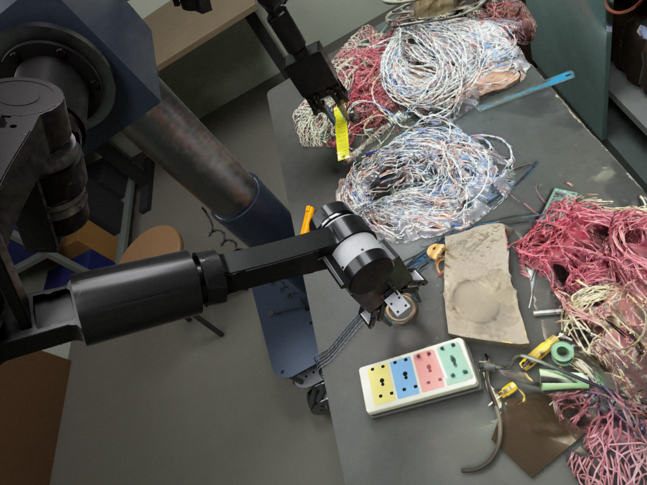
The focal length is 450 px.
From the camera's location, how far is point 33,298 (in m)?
0.389

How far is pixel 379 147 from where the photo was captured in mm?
1157

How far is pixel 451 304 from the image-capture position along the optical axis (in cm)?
82.7

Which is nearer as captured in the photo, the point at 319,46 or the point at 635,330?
the point at 635,330

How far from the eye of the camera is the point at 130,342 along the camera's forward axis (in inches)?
91.21

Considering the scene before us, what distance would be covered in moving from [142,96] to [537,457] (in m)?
0.854

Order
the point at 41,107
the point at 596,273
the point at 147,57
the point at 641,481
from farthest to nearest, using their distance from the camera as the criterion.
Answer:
the point at 147,57, the point at 596,273, the point at 641,481, the point at 41,107

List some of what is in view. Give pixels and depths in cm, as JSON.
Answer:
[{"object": "yellow printed strip", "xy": [339, 132], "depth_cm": 113.1}, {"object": "power strip", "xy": [450, 359], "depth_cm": 77.6}, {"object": "tangled wire coil", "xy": [473, 174], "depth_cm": 92.2}]

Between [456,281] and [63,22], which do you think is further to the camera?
[456,281]

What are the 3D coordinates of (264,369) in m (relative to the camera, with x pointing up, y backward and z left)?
(-0.530, -1.868, 0.245)

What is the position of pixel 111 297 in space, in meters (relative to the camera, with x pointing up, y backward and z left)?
(-0.048, -0.385, 0.182)

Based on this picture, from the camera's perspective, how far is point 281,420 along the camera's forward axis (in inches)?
67.69

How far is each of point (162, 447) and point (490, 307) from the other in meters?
1.664

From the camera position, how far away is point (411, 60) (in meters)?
1.229

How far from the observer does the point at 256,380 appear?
6.107 feet

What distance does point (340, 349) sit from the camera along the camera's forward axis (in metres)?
0.920

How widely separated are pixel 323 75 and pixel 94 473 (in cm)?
199.6

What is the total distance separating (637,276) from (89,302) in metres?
0.705
